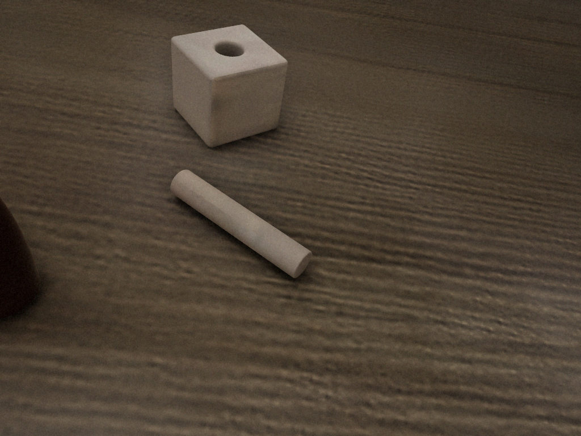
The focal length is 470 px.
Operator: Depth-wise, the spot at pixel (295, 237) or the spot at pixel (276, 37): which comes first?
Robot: the spot at pixel (295, 237)
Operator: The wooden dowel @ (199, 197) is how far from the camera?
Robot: 13.8cm
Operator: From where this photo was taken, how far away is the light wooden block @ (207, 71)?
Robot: 14.7cm
